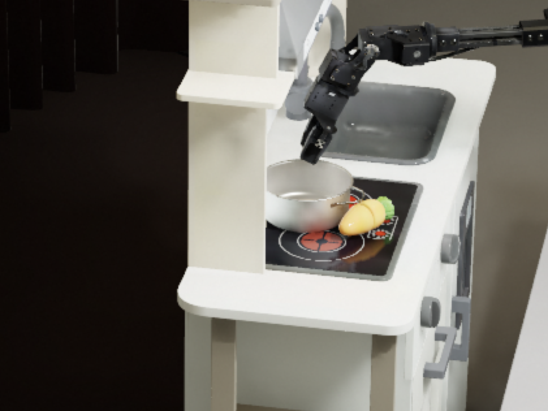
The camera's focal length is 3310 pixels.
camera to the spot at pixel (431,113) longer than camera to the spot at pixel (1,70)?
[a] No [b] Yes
a

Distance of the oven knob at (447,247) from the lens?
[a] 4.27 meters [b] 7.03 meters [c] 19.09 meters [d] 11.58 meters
a

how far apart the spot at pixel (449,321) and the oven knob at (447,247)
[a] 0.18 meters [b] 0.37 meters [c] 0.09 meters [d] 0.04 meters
a

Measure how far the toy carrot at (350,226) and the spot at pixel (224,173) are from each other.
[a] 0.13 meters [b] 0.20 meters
b

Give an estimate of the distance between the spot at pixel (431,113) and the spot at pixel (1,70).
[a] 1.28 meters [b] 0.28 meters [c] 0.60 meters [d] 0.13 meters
a

